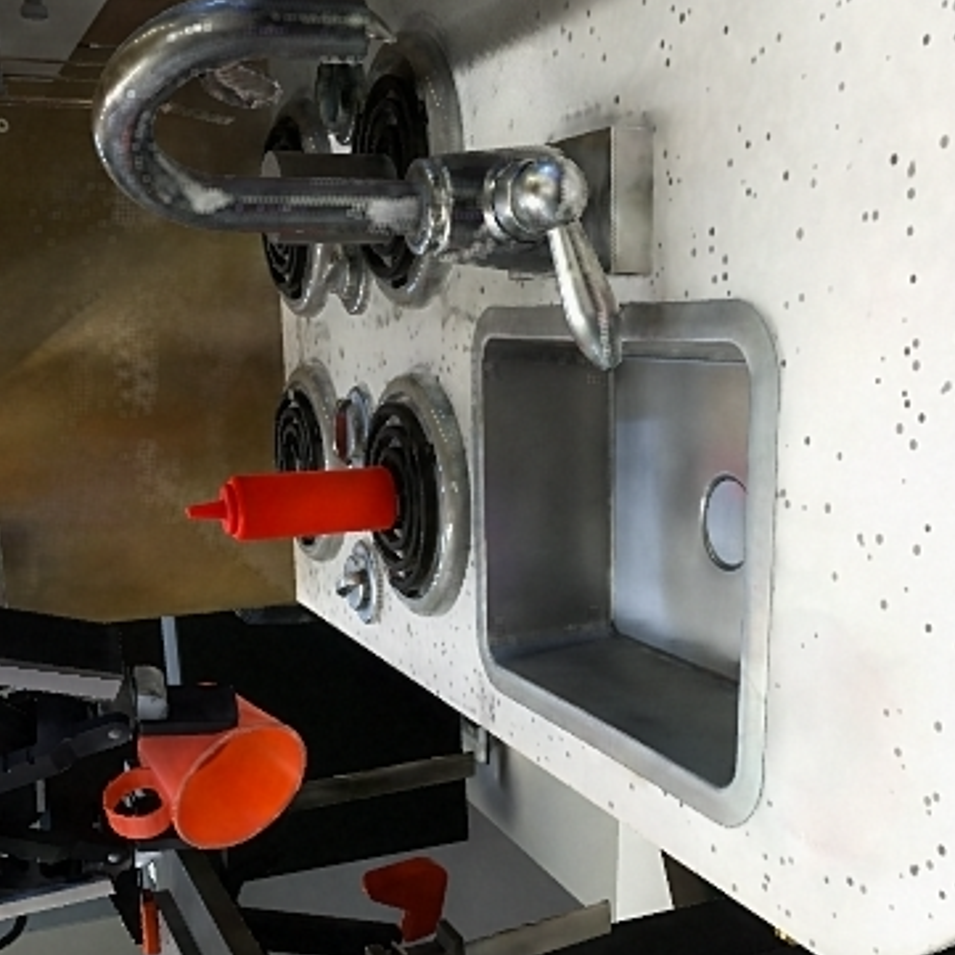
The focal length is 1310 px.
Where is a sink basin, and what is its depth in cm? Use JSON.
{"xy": [644, 445], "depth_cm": 63.4}
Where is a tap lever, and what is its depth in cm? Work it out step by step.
Location: (551, 181)
Opposite edges: (531, 161), (580, 349)
Size in pixels = √((580 − 531)² + (349 − 161)²) = 194 px
Actual size ≈ 6.6 cm
Depth = focal length × actual size ÷ size in pixels = 1310 × 6.6 ÷ 194 = 44.6 cm
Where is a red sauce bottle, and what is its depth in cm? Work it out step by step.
Location: (305, 514)
Opposite edges: (188, 512), (396, 495)
Size in pixels = √((396 − 188)² + (512 − 495)²) = 209 px
Actual size ≈ 11.1 cm
Depth = focal length × actual size ÷ size in pixels = 1310 × 11.1 ÷ 209 = 69.6 cm
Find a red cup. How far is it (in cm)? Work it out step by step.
Location: (234, 763)
Opposite edges: (111, 826), (303, 740)
Size in pixels = √((303 − 111)² + (826 − 740)²) = 210 px
Actual size ≈ 7.8 cm
Depth = focal length × actual size ÷ size in pixels = 1310 × 7.8 ÷ 210 = 48.7 cm
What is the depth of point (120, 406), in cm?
92.3
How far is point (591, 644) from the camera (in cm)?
67.4
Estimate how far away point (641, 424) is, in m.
0.63
